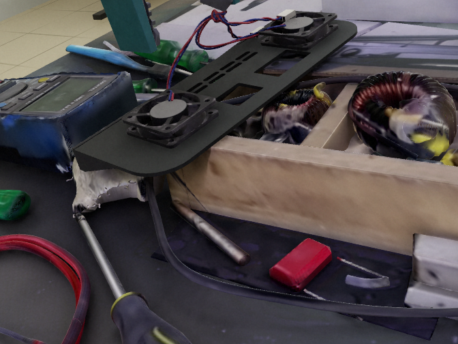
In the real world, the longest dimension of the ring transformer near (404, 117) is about 5 centimeters.
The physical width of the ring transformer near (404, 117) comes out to 4 centimeters.
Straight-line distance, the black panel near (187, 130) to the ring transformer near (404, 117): 11 centimeters.
